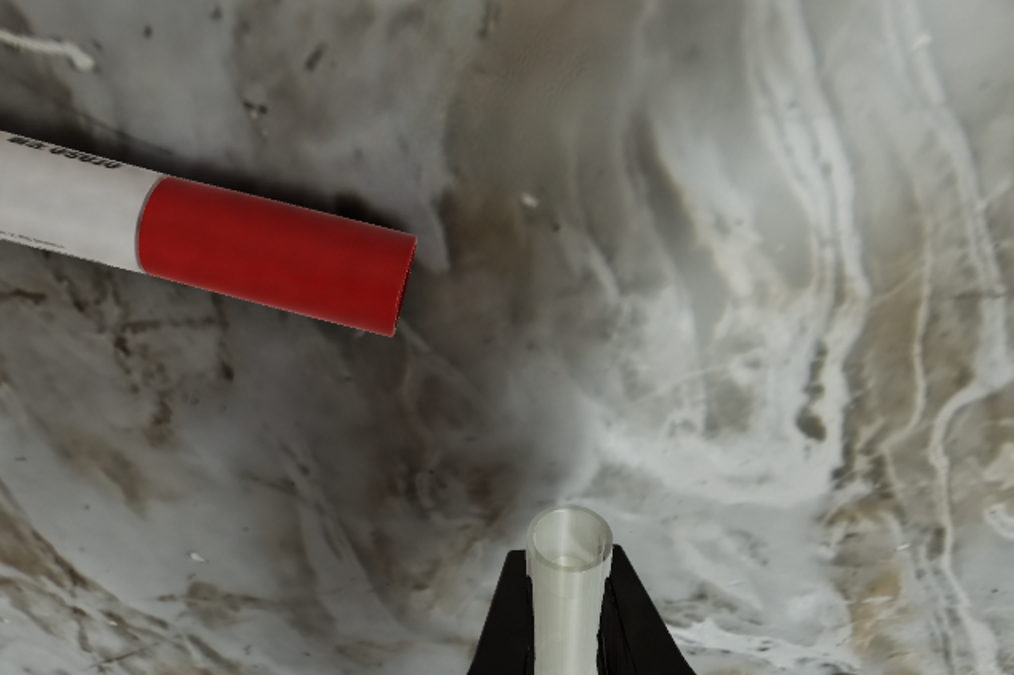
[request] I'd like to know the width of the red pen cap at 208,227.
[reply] 0.016 metres
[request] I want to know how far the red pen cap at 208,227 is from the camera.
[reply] 0.095 metres
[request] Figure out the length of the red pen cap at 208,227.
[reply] 0.038 metres
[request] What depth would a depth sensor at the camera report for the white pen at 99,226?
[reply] 0.094 metres
